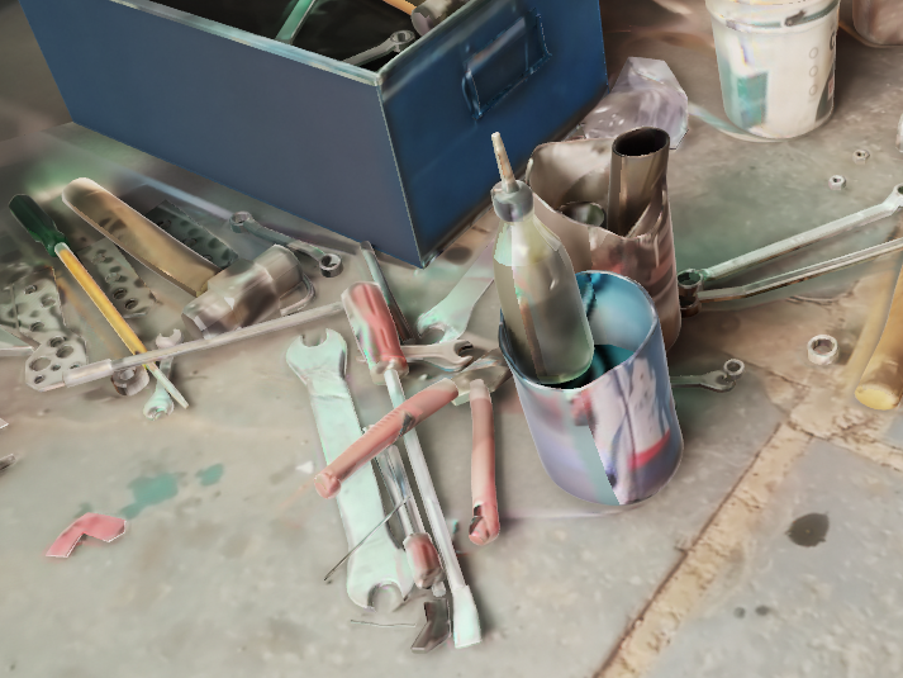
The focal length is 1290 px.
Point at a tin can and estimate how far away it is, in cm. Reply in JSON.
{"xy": [611, 444], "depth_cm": 78.2}
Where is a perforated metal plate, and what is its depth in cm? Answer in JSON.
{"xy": [44, 288], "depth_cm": 107.1}
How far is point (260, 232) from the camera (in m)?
1.084
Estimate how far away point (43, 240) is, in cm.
109.7
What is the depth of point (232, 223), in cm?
109.4
